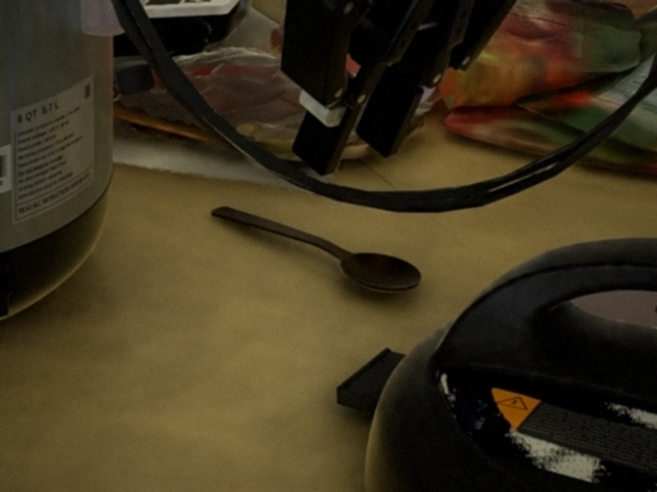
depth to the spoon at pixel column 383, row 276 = 35.2 inches
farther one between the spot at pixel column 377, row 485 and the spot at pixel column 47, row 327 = the spot at pixel column 47, row 327
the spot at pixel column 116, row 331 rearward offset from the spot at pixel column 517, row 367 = 4.6 inches
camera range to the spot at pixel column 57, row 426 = 29.6 inches
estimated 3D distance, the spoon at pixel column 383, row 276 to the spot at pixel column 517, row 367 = 7.4 inches
